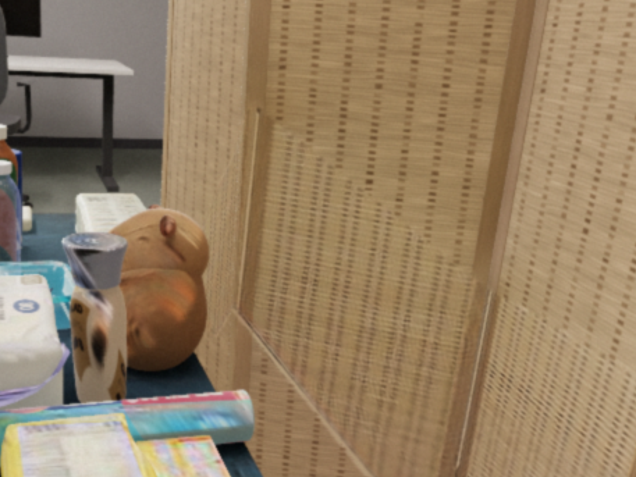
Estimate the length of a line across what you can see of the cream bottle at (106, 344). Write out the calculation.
Actual span ~ 5.0 cm
Edges: (72, 344), (126, 344)
Apparent span = 126 - 72 = 54 px
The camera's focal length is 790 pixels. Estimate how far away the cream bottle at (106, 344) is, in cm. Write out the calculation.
Depth = focal length * actual span / apparent span = 790 * 5.0 / 54 = 73.1 cm
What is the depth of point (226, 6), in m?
1.609
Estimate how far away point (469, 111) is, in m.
1.481
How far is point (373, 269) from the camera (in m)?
1.603
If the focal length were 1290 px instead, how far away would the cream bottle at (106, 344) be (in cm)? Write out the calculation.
Depth = focal length * actual span / apparent span = 1290 * 5.0 / 54 = 119.4 cm
